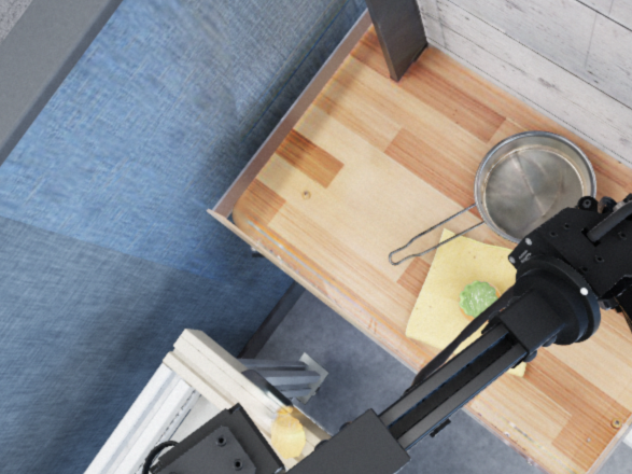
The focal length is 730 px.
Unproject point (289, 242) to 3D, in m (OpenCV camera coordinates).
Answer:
(-0.026, 0.006, 0.702)

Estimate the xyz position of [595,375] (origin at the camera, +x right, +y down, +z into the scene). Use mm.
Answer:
(236, 117, 609)

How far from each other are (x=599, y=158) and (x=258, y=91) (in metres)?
0.343

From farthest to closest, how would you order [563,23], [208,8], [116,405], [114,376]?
[116,405] > [114,376] > [208,8] > [563,23]

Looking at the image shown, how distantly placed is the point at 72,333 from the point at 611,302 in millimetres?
525

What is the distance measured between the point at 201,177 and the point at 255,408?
251mm

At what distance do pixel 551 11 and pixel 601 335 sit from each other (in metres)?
0.284

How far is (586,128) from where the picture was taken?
0.618 meters

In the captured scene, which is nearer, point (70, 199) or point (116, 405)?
point (70, 199)

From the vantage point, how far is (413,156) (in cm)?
68.4

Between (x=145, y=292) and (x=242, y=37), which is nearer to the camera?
(x=242, y=37)

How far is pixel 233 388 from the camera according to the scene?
0.695 meters

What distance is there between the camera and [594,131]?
611 mm

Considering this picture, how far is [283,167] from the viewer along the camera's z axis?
71.8 centimetres

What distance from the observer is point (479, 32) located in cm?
59.0

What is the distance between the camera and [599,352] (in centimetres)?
61.1

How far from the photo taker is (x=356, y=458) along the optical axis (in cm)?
30.7
